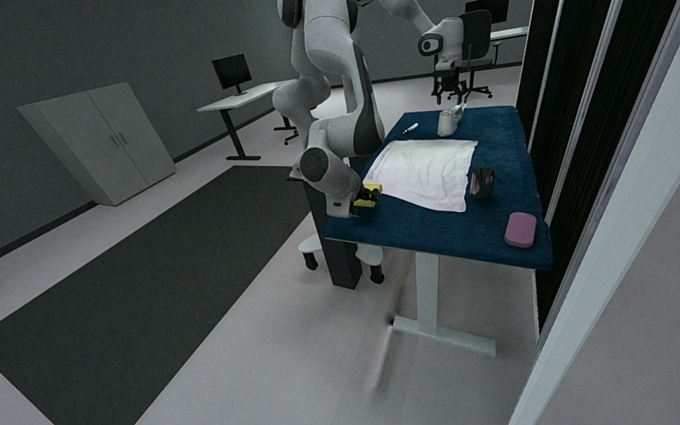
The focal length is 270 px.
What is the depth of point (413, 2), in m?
1.130
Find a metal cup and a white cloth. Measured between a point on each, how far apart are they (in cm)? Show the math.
Metal cup: at (482, 181), depth ≈ 80.4 cm
White cloth: at (438, 178), depth ≈ 98.6 cm
Gap in the image plane ≈ 7.3 cm
Depth gap = 98.6 − 80.4 = 18.2 cm
Straight-line distance = √(gap in the image plane² + depth gap²) = √(7.3² + 18.2²) = 19.6 cm
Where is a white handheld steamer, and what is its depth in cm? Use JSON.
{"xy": [446, 129], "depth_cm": 128.4}
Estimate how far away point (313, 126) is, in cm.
60.9
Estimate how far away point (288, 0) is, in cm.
66.4
